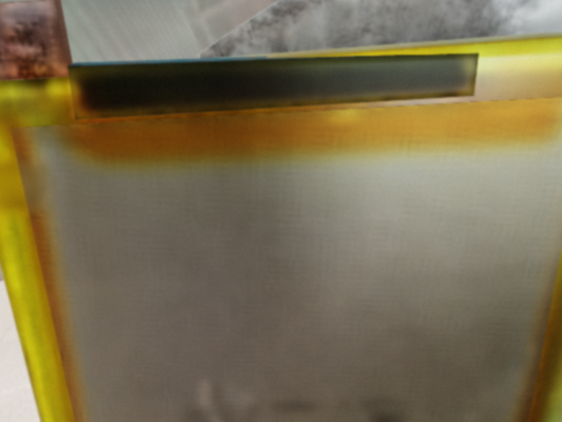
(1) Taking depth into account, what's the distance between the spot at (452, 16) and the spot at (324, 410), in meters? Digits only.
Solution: 0.053
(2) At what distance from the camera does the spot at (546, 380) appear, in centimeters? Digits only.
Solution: 6.8
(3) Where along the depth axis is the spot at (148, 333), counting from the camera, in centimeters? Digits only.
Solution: 6.6
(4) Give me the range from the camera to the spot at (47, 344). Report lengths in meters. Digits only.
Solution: 0.067
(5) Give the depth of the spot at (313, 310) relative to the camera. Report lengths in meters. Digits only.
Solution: 0.064
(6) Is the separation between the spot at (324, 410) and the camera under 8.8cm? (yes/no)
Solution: Yes.
